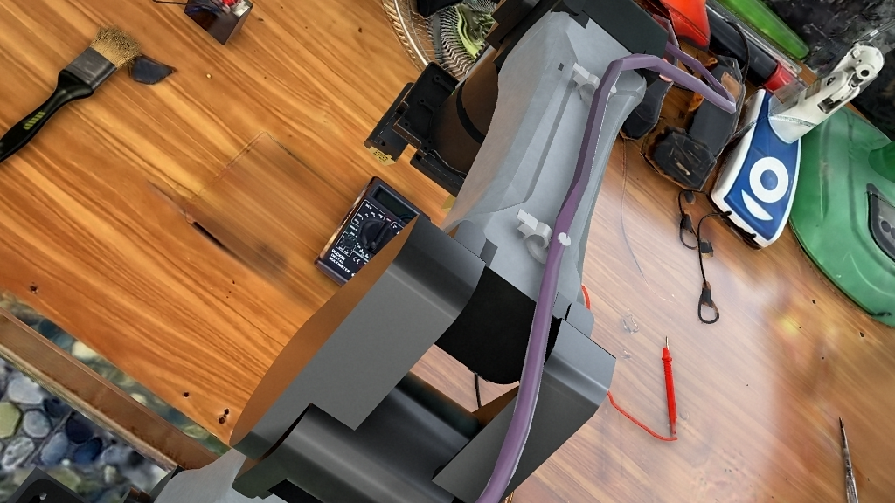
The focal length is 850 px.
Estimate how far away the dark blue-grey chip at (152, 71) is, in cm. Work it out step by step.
True span ≈ 3.3 cm
Endpoints: (131, 65), (165, 76)
Apparent span = √((165 − 131)² + (76 − 65)²) = 36 px
Depth = focal length × true span / apparent span = 850 × 3.3 / 36 = 77.9 cm
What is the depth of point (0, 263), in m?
0.678
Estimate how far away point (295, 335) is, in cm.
35.7
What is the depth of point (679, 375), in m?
1.020
